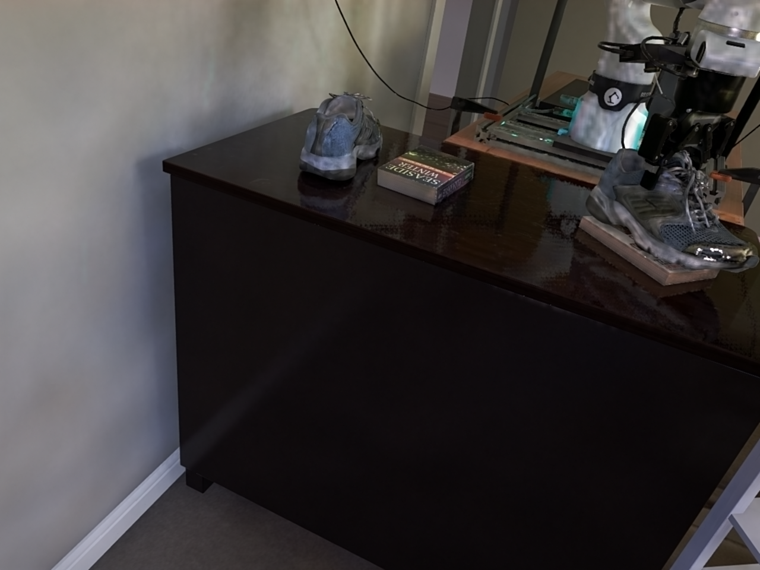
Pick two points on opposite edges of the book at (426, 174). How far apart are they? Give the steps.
True size ≈ 13.1 cm
Edge pixels: (389, 161), (461, 186)
Size in the image = √((461 - 389)² + (186 - 161)²) = 76 px
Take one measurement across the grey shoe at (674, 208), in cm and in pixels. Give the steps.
True size ≈ 25.0 cm
Edge pixels: (609, 163), (757, 264)
Size in the image = √((757 - 609)² + (264 - 163)²) = 179 px
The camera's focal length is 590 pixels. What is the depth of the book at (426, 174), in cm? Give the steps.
Distance from the camera = focal length × true size / size in the image = 590 × 13.1 / 76 = 101.7 cm
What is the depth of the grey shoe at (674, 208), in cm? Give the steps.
Distance from the camera = focal length × true size / size in the image = 590 × 25.0 / 179 = 82.4 cm
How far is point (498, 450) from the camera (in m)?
0.894
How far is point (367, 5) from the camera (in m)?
1.526
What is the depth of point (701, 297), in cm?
79.3
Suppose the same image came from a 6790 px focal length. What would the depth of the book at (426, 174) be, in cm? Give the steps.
Distance from the camera = focal length × true size / size in the image = 6790 × 13.1 / 76 = 1170.4 cm
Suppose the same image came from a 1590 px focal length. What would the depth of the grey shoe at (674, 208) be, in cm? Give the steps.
Distance from the camera = focal length × true size / size in the image = 1590 × 25.0 / 179 = 222.1 cm
